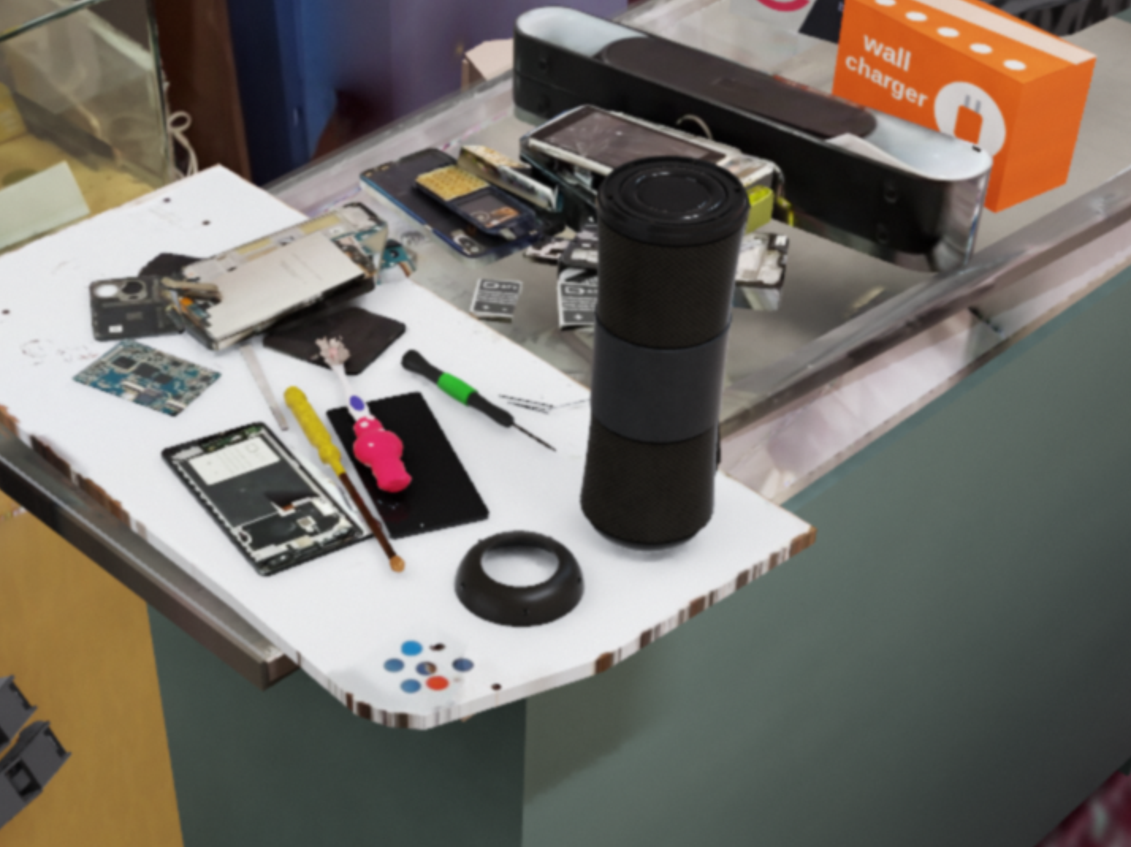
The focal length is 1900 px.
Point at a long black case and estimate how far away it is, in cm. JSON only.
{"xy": [902, 187], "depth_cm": 146.3}
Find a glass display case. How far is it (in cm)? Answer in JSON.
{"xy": [3, 155], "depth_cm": 198.4}
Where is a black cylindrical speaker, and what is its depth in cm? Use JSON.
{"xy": [632, 486], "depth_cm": 118.3}
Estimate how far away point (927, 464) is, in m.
1.628
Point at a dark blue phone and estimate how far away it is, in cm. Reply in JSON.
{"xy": [395, 195], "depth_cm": 156.8}
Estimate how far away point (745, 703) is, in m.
1.611
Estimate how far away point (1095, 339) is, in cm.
175.4
